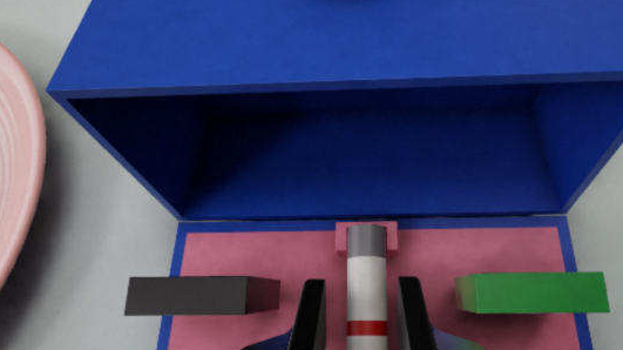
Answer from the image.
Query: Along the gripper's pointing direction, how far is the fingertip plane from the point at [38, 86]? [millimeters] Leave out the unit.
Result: 91
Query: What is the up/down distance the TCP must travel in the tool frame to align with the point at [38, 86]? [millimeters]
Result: 59 up
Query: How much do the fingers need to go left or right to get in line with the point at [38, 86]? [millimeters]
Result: 156 left
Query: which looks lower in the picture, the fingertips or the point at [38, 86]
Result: the fingertips
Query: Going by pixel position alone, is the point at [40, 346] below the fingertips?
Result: yes
